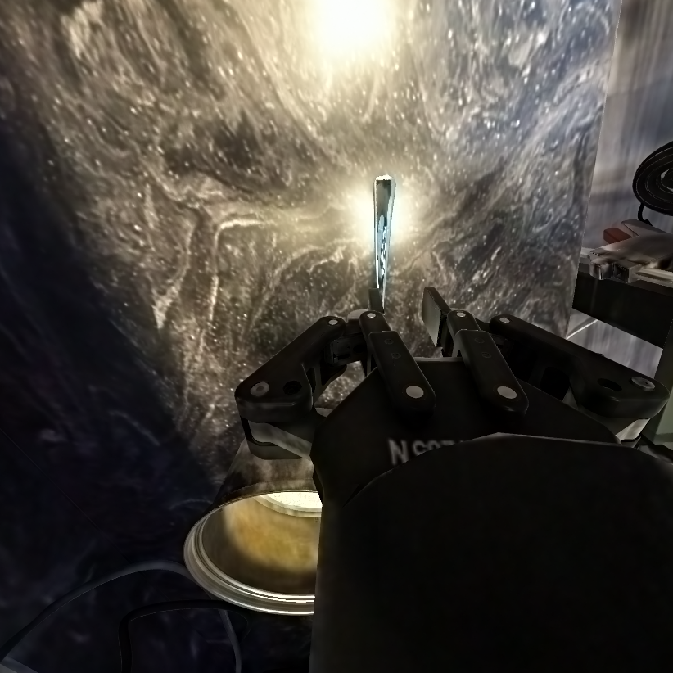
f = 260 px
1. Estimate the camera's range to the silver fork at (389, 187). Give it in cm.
Roughly 17.6 cm.
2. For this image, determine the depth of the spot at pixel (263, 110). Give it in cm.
Roughly 16.3 cm.
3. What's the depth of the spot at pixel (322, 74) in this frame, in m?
Roughly 0.151 m.
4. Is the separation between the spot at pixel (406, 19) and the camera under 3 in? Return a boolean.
False
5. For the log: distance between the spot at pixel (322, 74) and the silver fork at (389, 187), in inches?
Roughly 3.1 in.
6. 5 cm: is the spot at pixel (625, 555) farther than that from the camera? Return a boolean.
False
